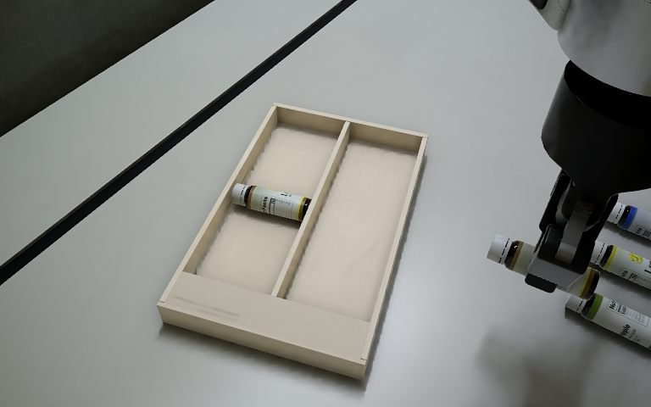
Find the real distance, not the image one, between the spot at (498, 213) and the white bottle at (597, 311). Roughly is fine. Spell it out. fourteen centimetres
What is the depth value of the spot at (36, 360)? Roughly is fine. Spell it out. forty-six centimetres
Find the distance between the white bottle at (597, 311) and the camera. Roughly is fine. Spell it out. forty-eight centimetres
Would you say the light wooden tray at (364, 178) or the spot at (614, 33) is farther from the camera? the light wooden tray at (364, 178)
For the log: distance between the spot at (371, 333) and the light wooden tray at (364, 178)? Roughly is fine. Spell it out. twenty centimetres
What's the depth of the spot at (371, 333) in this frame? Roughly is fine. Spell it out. forty-six centimetres
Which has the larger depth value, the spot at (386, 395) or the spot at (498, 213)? the spot at (498, 213)
